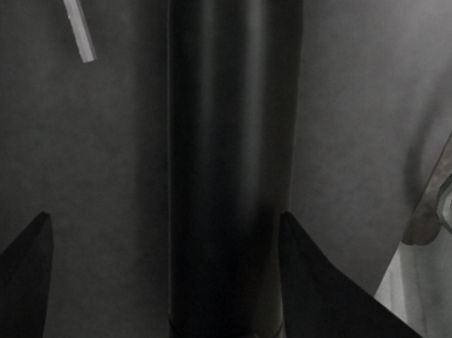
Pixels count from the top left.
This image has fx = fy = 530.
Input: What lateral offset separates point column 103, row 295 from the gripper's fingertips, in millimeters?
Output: 28 left
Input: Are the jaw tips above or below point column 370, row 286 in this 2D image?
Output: above
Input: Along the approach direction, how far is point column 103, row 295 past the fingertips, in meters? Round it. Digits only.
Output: 0.05
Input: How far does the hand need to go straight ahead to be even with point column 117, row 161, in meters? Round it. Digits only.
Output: 0.05
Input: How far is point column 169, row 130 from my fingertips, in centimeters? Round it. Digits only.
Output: 3
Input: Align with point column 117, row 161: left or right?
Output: left
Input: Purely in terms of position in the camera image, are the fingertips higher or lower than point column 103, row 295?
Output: higher
